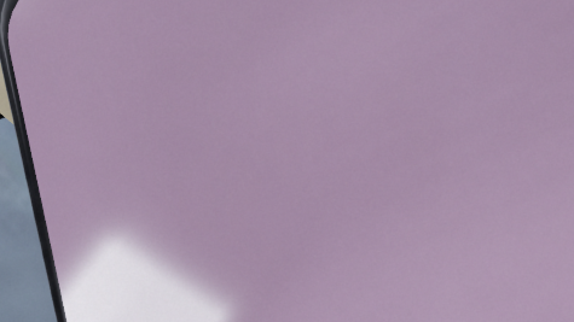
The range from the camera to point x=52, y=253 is 6 centimetres.
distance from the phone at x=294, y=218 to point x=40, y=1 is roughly 4 centimetres
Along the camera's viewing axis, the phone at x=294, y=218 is 5 centimetres out.
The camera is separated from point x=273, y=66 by 5 centimetres.
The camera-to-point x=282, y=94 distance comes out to 5 centimetres.
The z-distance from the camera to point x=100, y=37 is 5 centimetres.
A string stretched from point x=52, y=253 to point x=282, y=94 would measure 3 centimetres.
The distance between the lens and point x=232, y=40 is 5 centimetres.
